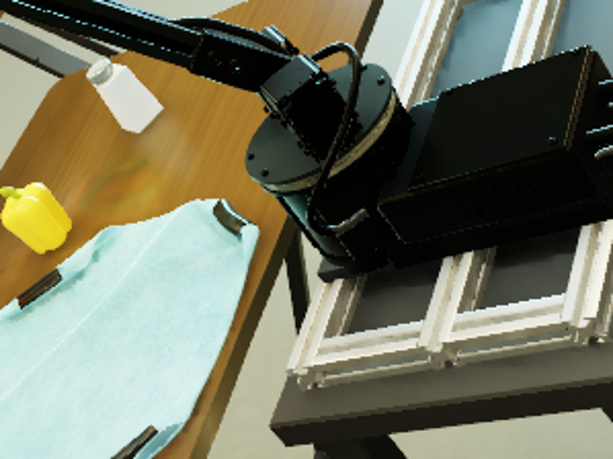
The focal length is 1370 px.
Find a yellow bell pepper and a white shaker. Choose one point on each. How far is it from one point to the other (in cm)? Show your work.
Yellow bell pepper: pixel (21, 212), depth: about 118.1 cm
White shaker: pixel (117, 91), depth: about 125.6 cm
Offset in the image plane: about 14.1 cm
Depth offset = 125.6 - 118.1 = 7.5 cm
Straight-line distance = sqrt(offset in the image plane^2 + depth offset^2) = sqrt(14.1^2 + 7.5^2) = 16.0 cm
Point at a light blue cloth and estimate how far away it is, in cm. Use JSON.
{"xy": [160, 302], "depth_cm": 102.9}
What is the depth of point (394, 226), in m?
0.780
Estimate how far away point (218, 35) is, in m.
0.753
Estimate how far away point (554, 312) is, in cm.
70.6
